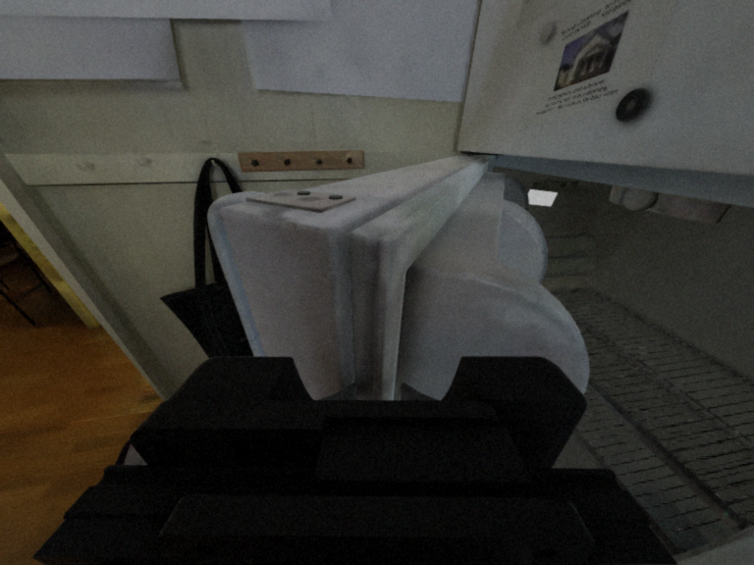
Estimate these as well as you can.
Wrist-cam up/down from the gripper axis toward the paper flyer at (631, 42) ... Up
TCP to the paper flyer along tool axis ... 24.3 cm
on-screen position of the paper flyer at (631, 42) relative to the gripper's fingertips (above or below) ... Above
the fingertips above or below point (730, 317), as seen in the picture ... Below
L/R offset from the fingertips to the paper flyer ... Right by 27.4 cm
